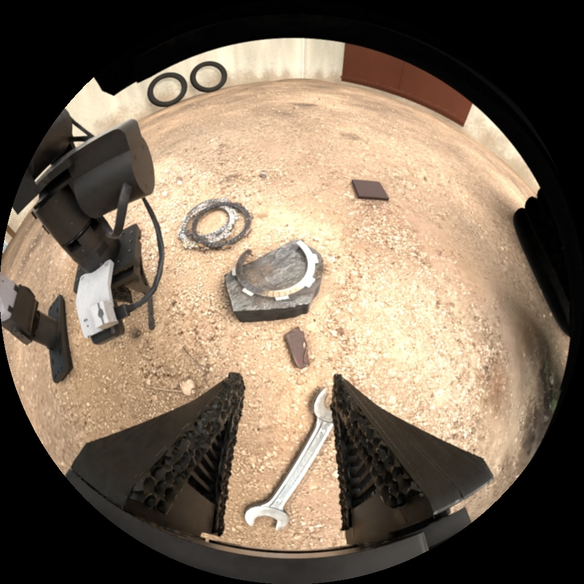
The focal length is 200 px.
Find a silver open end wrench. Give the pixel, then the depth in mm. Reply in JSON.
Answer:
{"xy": [309, 447], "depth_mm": 186}

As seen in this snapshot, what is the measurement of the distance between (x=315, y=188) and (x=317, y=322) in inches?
11.72

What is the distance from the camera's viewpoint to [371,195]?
377mm

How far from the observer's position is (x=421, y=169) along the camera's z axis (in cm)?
48.0

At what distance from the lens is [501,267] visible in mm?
314

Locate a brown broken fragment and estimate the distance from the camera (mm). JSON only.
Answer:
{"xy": [292, 339], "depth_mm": 252}

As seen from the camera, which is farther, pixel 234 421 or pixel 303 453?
pixel 303 453

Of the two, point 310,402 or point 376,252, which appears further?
point 376,252

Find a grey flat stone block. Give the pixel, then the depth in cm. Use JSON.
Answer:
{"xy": [264, 276], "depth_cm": 26.7}

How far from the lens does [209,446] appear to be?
0.046m

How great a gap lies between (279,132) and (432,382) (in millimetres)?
819

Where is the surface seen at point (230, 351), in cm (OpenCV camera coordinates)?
(-8.1, 7.8, 24.9)

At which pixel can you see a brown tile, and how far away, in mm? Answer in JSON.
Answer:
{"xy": [360, 187], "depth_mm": 391}

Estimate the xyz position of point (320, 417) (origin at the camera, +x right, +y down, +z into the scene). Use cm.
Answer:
(3.4, 14.6, 20.2)

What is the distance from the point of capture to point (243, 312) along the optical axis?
0.801ft

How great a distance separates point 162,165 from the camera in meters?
0.466

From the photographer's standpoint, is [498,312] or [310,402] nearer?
[310,402]

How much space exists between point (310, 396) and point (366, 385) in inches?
2.89

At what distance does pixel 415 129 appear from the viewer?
0.800 meters

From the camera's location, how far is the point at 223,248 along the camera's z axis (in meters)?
0.318

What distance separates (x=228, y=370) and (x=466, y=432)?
381 mm
